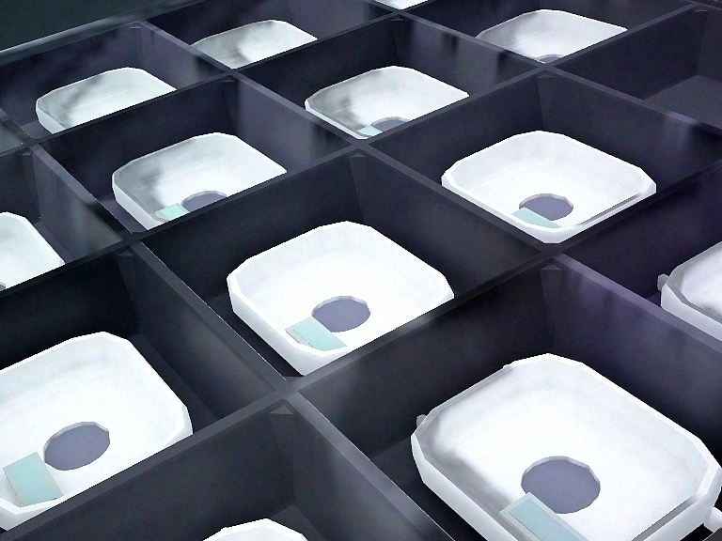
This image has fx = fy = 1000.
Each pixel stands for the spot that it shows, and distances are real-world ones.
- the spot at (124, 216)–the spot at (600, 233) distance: 13.4 centimeters.
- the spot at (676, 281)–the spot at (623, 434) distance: 4.1 centimeters.
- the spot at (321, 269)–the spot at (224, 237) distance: 2.4 centimeters.
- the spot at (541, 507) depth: 16.5 centimeters.
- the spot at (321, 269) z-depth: 23.6 centimeters.
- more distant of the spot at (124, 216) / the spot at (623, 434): The spot at (124, 216).
